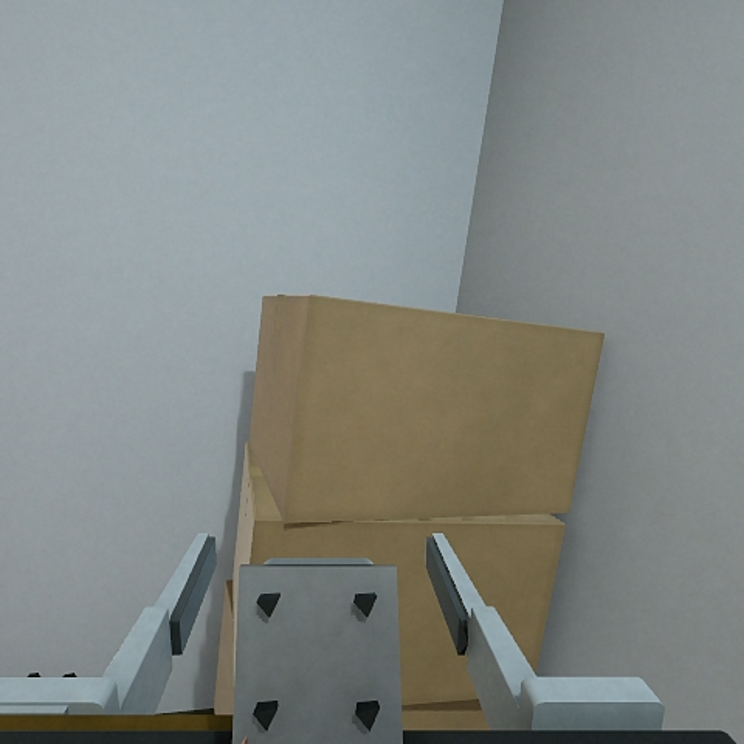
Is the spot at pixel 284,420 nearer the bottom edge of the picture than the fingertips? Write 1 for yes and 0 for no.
0.

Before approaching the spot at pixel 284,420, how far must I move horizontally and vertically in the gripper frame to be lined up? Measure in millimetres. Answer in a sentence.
It's 52 millimeters left and 83 millimeters down in the gripper's frame.

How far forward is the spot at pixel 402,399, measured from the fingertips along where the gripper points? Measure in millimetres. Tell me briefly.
The spot at pixel 402,399 is 428 millimeters ahead.

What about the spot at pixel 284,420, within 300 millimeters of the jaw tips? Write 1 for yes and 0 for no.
0

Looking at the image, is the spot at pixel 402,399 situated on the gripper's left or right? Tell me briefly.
I'd say right.

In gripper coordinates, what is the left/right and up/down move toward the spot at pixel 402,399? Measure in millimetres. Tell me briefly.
Shift 109 millimeters right and 49 millimeters down.

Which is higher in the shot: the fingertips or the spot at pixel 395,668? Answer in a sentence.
In the shot, the fingertips appear higher than the spot at pixel 395,668.

